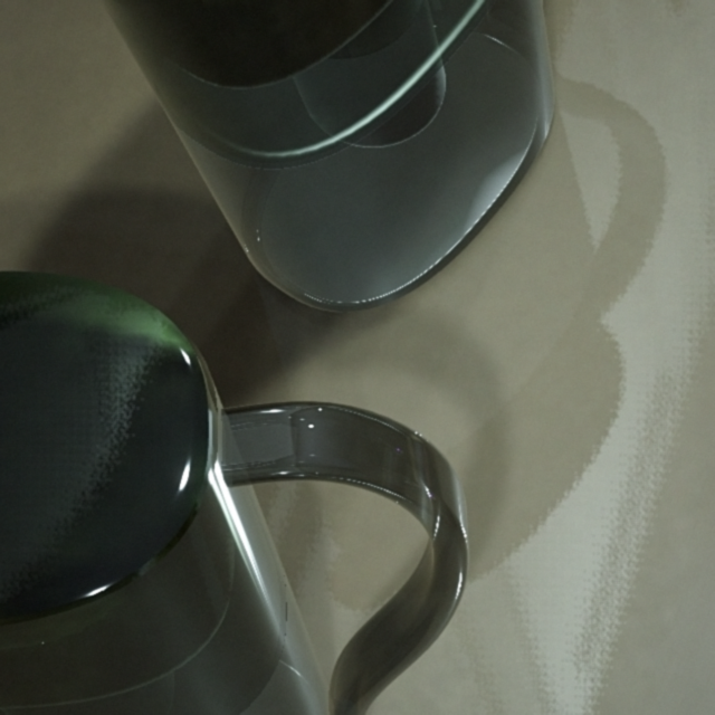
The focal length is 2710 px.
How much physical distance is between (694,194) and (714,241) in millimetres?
22

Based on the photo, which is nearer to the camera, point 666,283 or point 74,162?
point 666,283

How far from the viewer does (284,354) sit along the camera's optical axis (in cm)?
102.3

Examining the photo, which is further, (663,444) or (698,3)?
(698,3)

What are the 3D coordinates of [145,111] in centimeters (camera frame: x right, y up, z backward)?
(-8.5, 9.9, -108.4)

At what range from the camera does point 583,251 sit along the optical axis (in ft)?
3.35

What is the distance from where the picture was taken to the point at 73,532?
0.72m

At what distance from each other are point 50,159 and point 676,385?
27.1 cm

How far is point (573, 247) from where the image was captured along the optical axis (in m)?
1.02

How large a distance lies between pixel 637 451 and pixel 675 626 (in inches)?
2.71

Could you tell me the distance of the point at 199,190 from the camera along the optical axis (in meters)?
1.06

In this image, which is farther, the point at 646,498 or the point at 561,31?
the point at 561,31

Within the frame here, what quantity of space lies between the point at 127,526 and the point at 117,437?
2.6 centimetres

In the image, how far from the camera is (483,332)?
1013 millimetres

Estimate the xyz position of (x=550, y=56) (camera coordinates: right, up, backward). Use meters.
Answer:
(0.076, 0.118, -1.063)

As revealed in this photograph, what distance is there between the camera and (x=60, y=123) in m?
1.09

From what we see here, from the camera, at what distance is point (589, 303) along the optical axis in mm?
1011

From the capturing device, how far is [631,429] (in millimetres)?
985

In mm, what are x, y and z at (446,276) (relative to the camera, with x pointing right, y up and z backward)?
(34, 31, -1027)

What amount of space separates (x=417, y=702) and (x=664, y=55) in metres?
0.28

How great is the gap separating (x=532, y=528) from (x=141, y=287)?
0.19 m
